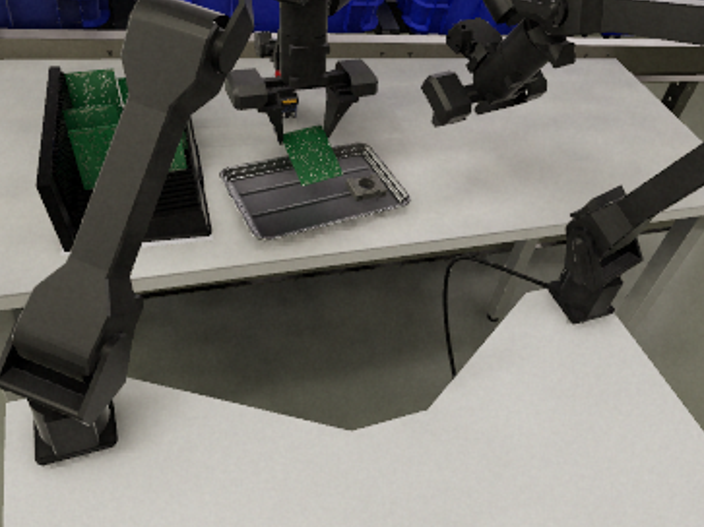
Q: Please report the distance between the lens and the spot at (363, 309).
A: 189.7 centimeters.
Q: The spot at (495, 504) — depth?
A: 62.7 centimeters.
Q: Please report the distance between the lens and the green circuit board at (319, 159).
A: 86.6 centimeters.
Q: From the camera, how far is the spot at (90, 491)?
A: 59.6 centimeters.
Q: How far apart, point to point, are the green circuit board at (319, 159) and the spot at (154, 90)?
A: 36.2 centimeters.
Q: Check whether the spot at (255, 301) lies at a greater depth than the spot at (154, 90). Reply YES or NO.
A: YES.
